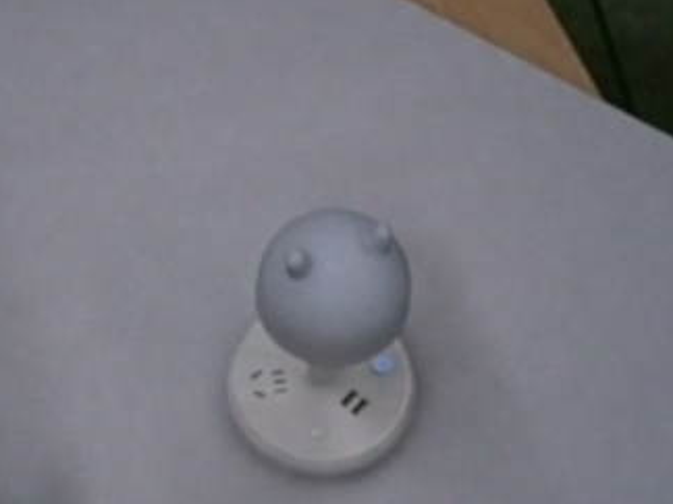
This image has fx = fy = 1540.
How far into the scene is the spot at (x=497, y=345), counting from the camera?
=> Roughly 40.5 in.
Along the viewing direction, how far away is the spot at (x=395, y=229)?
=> Around 41.9 in.
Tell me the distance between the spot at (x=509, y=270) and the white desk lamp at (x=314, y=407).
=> Somewhere around 7.1 in.
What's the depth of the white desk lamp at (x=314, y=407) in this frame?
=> The white desk lamp at (x=314, y=407) sits about 38.0 in away.
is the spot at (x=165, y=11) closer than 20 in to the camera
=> nope
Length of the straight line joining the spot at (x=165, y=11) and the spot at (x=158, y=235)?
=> It's about 7.5 in.
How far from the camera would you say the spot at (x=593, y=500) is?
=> 38.6 in.
